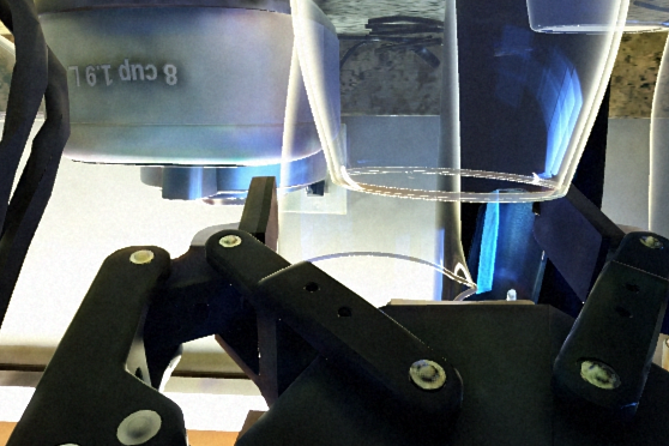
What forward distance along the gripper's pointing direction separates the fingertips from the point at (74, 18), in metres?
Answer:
0.163m.
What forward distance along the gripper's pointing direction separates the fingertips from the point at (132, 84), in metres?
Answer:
0.144m.
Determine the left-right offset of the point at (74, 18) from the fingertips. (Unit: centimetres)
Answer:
Left by 17.8cm.
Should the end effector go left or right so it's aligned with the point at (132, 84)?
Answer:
Left.
